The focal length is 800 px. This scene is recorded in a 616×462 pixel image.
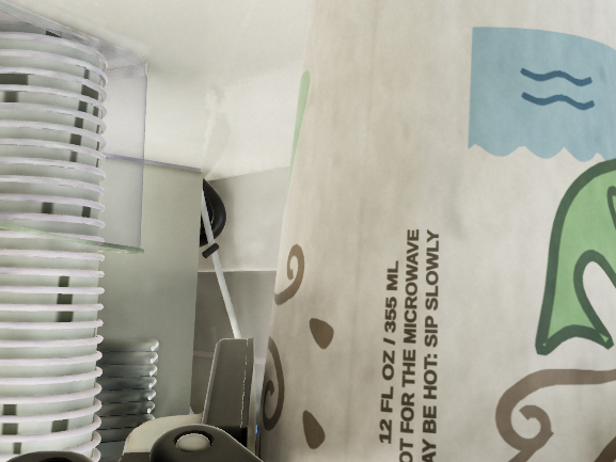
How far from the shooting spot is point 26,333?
411 millimetres

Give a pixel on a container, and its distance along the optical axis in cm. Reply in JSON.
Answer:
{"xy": [87, 171], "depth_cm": 42.9}

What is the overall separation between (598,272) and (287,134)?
1.852 ft

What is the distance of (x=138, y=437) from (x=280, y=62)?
1.247 ft

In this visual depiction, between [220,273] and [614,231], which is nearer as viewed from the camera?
[614,231]

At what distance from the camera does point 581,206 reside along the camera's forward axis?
0.127m

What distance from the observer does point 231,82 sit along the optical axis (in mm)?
526

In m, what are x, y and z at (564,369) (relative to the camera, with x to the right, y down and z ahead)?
(0.039, 0.021, 0.122)

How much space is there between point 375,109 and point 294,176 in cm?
2.4

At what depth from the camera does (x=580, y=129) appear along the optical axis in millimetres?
130

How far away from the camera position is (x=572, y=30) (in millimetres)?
133

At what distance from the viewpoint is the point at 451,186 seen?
126 mm

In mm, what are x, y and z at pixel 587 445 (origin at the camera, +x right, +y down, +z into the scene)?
(42, 32, 121)

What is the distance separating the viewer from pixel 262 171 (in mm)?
862

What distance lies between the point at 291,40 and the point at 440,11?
316mm

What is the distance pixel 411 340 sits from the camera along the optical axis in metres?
0.124

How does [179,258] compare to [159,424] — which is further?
[179,258]
